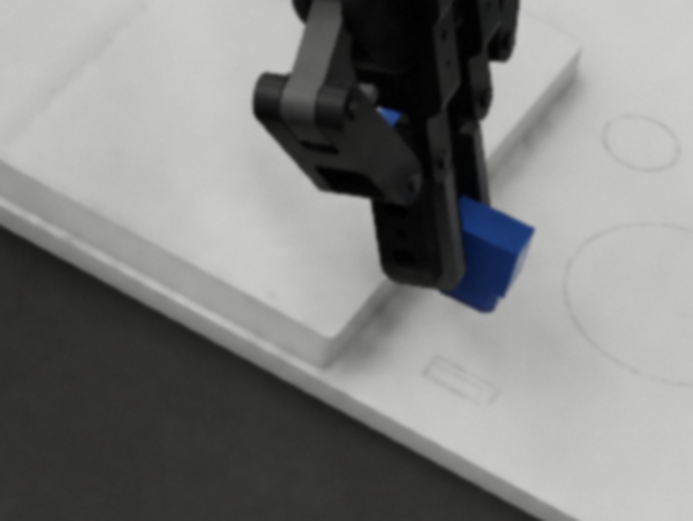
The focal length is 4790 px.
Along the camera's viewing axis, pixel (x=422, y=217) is 4.0 feet out.
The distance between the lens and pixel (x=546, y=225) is 4.3 feet.
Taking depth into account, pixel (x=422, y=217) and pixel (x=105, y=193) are 0.3 feet apart.
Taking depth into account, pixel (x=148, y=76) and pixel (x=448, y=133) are 0.4 feet apart.
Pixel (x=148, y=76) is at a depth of 4.3 feet.
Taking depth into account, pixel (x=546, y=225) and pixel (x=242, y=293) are 0.3 feet apart.
